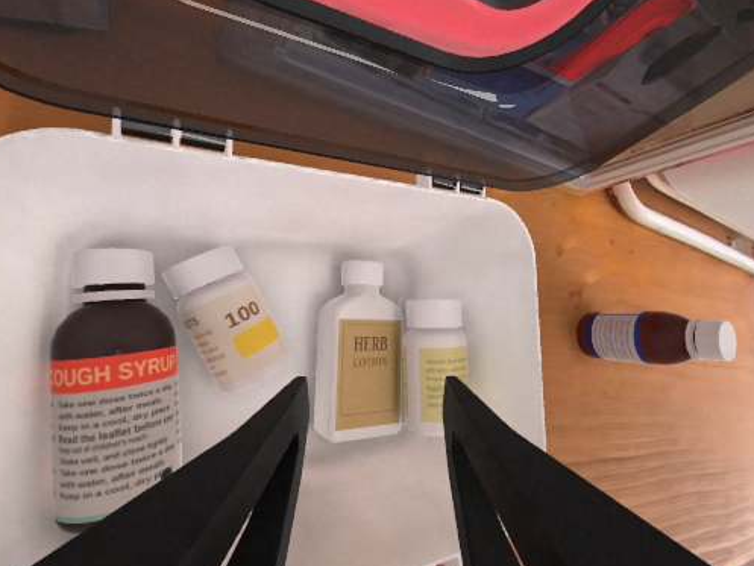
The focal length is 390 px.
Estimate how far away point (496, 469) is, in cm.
6.7
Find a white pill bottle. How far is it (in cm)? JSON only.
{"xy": [226, 323], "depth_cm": 18.7}
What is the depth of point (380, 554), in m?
0.161
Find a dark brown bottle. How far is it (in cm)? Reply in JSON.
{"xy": [103, 469], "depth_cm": 15.3}
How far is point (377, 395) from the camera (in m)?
0.230
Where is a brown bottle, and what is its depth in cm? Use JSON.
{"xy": [601, 331], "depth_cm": 35.2}
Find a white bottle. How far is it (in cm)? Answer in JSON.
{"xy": [363, 364], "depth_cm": 22.7}
